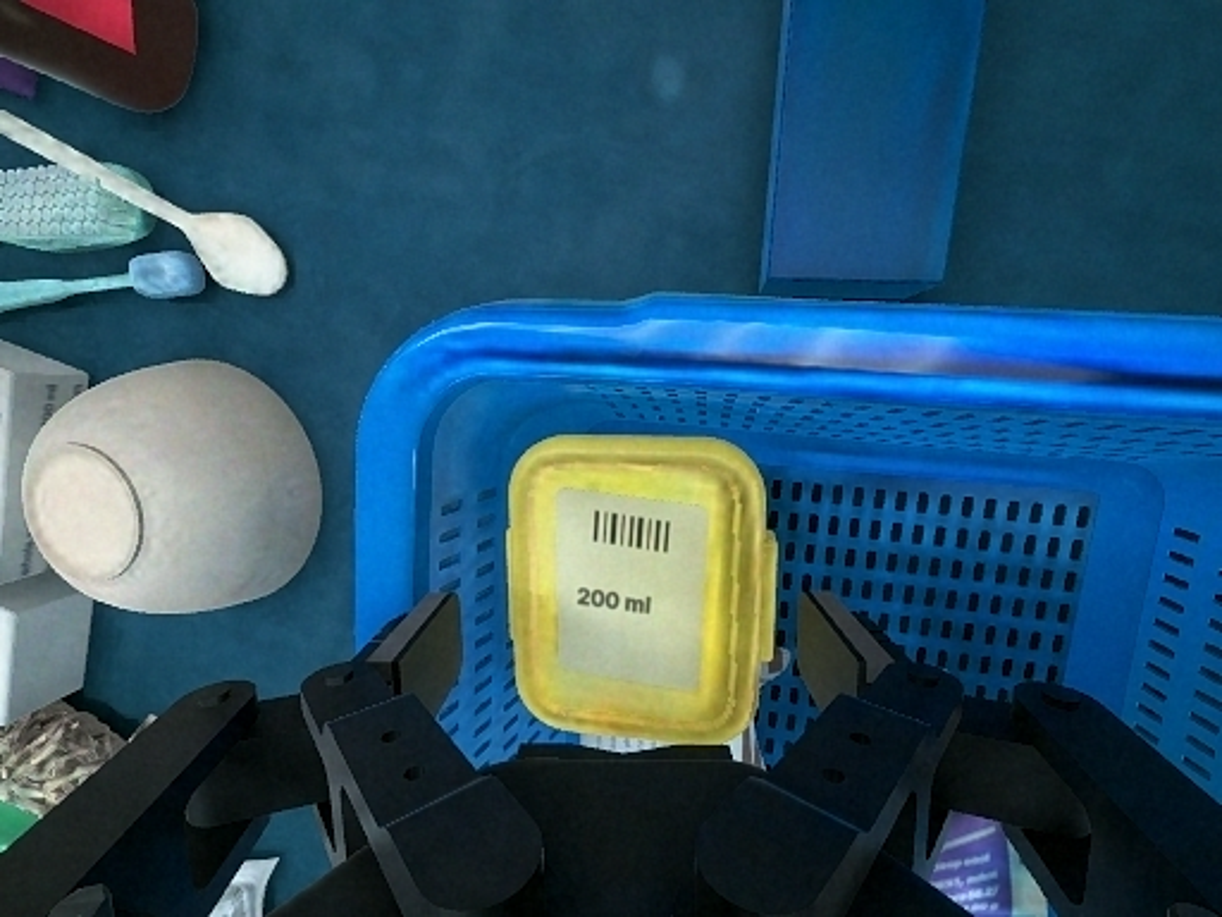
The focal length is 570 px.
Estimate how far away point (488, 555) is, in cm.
17.4
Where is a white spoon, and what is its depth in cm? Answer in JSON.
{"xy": [237, 259], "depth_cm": 24.9}
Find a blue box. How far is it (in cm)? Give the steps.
Position in the image: (836, 218)
Opposite edges: (771, 139), (963, 155)
Span in the image = sqrt((963 - 771)^2 + (155 - 139)^2) = 193 px
Physical span ≈ 5.4 cm
Depth = focal length * physical span / span in the image = 570 * 5.4 / 193 = 15.9 cm
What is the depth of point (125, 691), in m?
0.303
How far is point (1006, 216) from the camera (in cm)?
19.4
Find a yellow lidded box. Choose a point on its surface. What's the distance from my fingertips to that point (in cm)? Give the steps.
Where the fingertips would meet: at (628, 618), depth ≈ 15.0 cm
Yellow lidded box: at (614, 638), depth ≈ 16.6 cm
Forward = object depth - fingertip depth = 16.6 - 15.0 = 1.6 cm
Right of the fingertips ≈ -0.3 cm
Down from the fingertips ≈ 1.1 cm
Total distance = sqrt(forward^2 + right^2 + down^2) = sqrt(1.6^2 + (-0.3)^2 + 1.1^2) = 2.0 cm
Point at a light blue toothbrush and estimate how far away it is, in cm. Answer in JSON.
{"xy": [48, 292], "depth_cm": 25.8}
